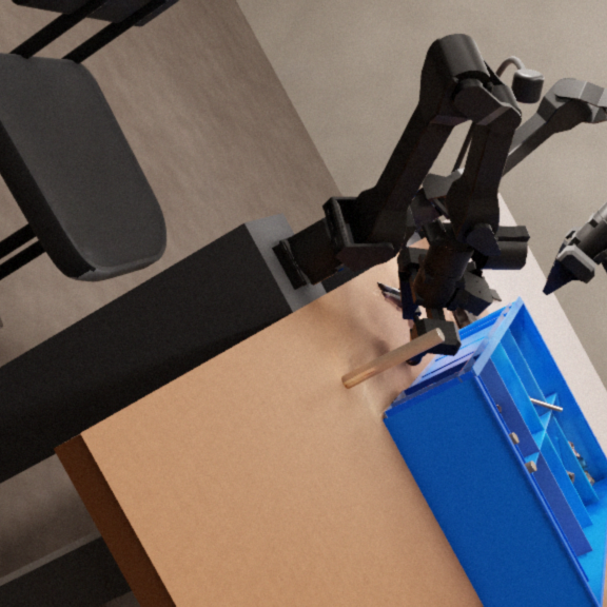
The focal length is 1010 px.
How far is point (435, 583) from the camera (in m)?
1.234
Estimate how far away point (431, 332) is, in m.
1.231
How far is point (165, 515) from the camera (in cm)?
81.9
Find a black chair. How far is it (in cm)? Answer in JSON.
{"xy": [111, 236], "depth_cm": 156.6}
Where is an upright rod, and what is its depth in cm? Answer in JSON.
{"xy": [365, 370], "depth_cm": 125.9}
